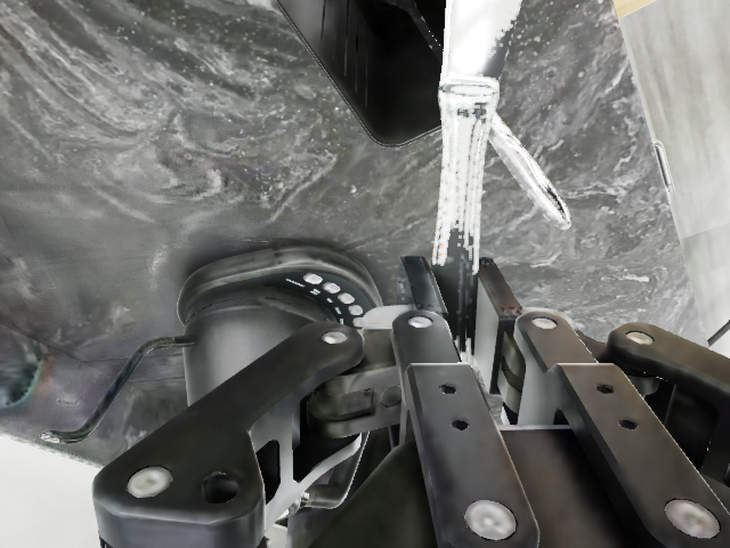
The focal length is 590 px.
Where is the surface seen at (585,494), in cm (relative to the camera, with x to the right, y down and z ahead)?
(3.1, 3.1, 8.4)

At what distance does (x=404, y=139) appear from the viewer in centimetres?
28.4

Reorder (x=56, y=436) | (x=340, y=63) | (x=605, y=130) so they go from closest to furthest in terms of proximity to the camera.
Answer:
(x=340, y=63)
(x=56, y=436)
(x=605, y=130)

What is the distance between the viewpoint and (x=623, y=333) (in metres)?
0.123

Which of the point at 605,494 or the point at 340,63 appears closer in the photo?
the point at 605,494

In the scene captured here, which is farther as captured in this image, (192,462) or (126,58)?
(126,58)

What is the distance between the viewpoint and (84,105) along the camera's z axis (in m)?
0.392

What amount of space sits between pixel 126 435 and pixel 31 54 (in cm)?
45.6

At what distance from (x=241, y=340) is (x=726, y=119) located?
1.517 meters

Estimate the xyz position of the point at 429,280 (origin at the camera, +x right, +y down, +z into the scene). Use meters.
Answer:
(0.016, 0.002, 0.149)

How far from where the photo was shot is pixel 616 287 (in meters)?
0.580

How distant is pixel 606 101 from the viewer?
1.323 feet

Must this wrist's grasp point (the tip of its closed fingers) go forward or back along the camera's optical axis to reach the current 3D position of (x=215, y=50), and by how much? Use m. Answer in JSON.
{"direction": "forward", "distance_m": 0.192}

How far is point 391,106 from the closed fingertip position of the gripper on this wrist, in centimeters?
15.6

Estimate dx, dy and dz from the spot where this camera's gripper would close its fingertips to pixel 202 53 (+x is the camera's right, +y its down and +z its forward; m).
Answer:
(-0.123, -0.140, 0.193)

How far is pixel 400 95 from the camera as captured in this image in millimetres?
304

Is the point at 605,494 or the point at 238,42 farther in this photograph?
the point at 238,42

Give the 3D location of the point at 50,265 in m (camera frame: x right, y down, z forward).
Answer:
(-0.278, -0.008, 0.524)

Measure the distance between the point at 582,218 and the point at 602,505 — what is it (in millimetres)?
449

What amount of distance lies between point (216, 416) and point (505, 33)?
4.09 inches

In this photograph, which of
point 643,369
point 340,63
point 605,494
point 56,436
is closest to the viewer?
point 605,494

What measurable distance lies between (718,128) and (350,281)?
1.432m

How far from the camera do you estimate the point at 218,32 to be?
354mm

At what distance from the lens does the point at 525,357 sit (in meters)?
0.120

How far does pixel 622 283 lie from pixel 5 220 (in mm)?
551

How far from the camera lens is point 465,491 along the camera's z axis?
0.246 feet

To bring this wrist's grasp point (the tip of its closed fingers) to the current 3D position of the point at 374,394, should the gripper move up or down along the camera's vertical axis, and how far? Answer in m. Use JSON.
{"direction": "down", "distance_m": 0.020}
